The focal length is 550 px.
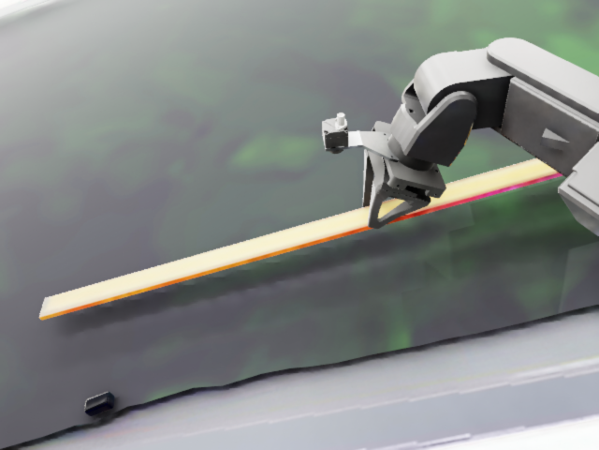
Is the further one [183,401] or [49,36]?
[49,36]

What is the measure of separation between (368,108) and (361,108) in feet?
0.037

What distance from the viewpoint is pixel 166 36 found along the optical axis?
4.222 ft

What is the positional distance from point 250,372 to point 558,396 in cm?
31.8

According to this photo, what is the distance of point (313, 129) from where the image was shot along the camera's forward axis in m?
0.885

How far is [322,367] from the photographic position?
60.8 centimetres

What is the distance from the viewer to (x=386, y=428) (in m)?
0.543

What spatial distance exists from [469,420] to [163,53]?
102.0cm

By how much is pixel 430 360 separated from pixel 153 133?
26.70 inches

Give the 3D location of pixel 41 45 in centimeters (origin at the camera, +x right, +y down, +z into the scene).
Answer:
(-69.7, -48.5, 148.1)

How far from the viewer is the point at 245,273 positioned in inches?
28.50

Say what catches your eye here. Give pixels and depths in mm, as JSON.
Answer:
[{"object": "small black block", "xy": [101, 400], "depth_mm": 636}, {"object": "long yellow strip", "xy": [259, 246], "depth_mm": 690}]

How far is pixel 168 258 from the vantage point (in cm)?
78.5

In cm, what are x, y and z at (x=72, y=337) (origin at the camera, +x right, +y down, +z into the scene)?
(-30.7, 15.1, 74.0)

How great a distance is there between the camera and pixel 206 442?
0.590 metres

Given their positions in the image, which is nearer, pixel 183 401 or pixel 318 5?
pixel 183 401

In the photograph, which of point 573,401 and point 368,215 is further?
point 368,215

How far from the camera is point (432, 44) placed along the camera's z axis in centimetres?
94.5
